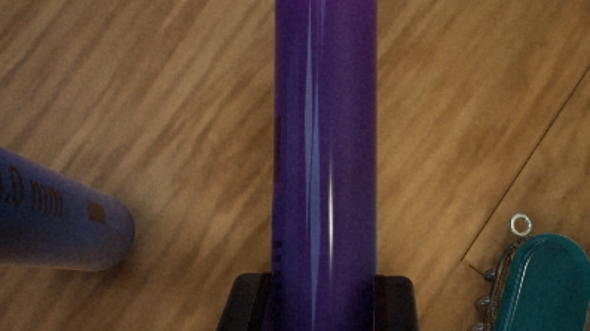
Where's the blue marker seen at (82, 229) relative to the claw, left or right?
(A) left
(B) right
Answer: A
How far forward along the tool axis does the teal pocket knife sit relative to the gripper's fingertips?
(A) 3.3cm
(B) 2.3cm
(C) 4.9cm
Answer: A
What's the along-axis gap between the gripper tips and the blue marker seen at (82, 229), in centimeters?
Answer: 1.4cm
